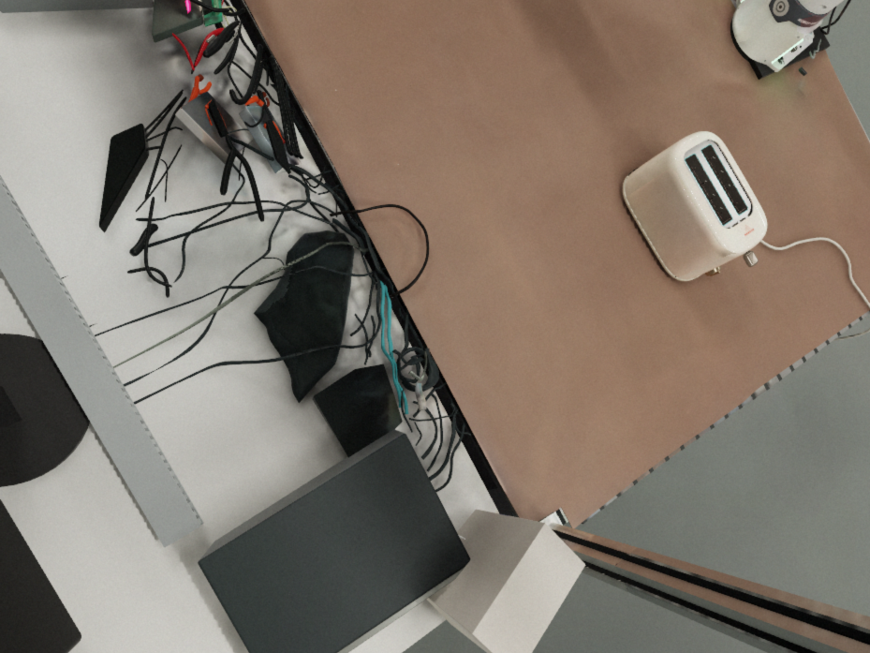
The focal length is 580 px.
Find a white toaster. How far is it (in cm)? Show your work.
Position in the image: (666, 201)
Endpoints: (662, 151), (726, 262)
Size in pixels = √((726 - 662)² + (262 - 151)²) = 128 px
Physical size ≈ 21.9 cm
Distance = focal length × physical size / size in pixels = 580 × 21.9 / 128 = 99.2 cm
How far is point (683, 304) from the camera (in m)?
1.120
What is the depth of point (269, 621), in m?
0.724
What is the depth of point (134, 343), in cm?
82.7
